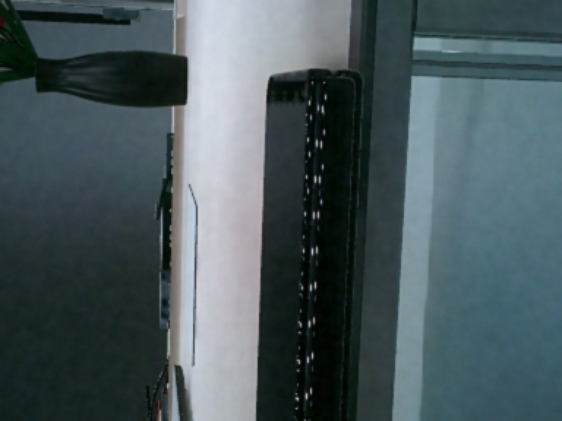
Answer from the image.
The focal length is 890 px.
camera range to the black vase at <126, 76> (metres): 1.176
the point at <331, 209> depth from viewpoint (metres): 0.188
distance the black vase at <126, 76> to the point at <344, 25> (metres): 0.999
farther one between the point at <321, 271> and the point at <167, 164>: point at <167, 164>
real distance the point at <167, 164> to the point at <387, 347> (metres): 1.139
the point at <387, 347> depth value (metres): 0.365
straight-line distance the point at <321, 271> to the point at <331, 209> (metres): 0.013
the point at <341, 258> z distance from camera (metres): 0.190
